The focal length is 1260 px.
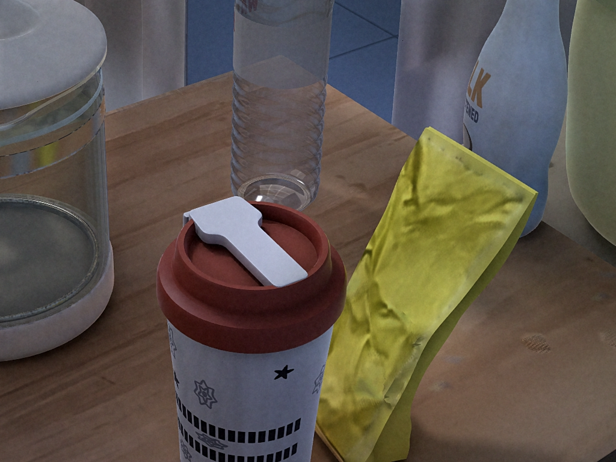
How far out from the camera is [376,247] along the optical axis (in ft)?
2.280

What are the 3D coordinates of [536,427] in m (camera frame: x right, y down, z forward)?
(0.135, 0.116, 0.742)

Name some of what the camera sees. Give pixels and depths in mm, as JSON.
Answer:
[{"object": "yellow bag", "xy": [434, 222], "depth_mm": 670}]

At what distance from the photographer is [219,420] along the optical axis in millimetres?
580

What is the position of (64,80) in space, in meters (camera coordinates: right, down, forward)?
(-0.131, -0.081, 0.679)

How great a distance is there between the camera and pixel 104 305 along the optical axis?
2.622 feet

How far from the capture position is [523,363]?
0.788m

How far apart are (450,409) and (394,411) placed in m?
0.088

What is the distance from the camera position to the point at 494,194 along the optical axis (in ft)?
2.135

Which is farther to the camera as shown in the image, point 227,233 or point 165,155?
point 165,155

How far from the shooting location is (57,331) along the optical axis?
0.765 m

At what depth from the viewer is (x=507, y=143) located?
0.842 meters

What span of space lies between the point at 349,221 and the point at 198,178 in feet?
0.394

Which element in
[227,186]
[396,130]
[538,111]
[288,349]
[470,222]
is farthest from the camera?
[396,130]

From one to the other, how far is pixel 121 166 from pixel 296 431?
400 millimetres

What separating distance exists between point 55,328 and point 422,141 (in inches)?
9.90

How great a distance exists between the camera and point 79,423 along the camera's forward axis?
72.4 centimetres

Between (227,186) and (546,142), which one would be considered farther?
(227,186)
